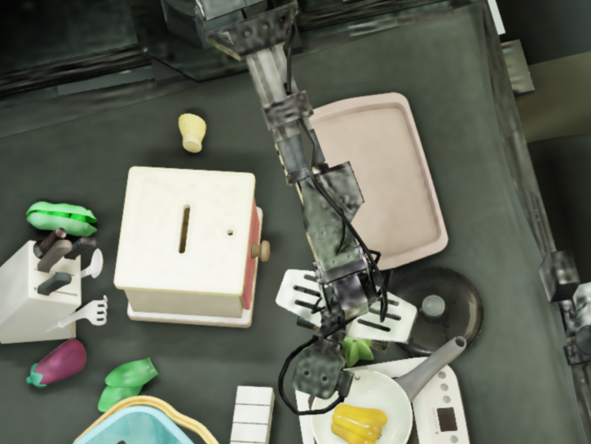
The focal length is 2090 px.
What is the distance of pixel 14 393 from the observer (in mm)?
2437

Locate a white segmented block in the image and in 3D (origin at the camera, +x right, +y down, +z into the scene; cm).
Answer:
[238,430], at (-6.4, 23.5, 236.5)

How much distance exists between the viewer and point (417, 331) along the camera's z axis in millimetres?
2417

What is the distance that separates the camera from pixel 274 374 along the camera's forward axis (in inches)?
95.43

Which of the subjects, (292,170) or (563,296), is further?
(563,296)

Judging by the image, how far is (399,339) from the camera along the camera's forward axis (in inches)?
88.65

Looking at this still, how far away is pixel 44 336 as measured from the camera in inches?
96.17

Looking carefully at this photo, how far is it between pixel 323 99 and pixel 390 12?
0.14m

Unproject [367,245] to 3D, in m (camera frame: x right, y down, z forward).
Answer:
(0.085, 0.027, 2.476)

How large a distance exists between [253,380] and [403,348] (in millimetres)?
178

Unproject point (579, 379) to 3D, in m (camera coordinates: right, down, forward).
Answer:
(0.326, 0.180, 2.396)

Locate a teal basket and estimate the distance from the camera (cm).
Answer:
(140, 413), 228.3 cm

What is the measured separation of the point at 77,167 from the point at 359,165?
1.127ft

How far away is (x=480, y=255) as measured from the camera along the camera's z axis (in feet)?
8.08

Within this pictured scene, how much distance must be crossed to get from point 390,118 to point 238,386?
392 millimetres

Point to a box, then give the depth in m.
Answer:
(164, 260), 2.371 m

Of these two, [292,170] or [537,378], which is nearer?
[292,170]

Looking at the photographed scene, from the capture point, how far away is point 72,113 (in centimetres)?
257.9

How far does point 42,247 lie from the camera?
2350 millimetres

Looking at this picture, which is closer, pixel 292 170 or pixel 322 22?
pixel 292 170
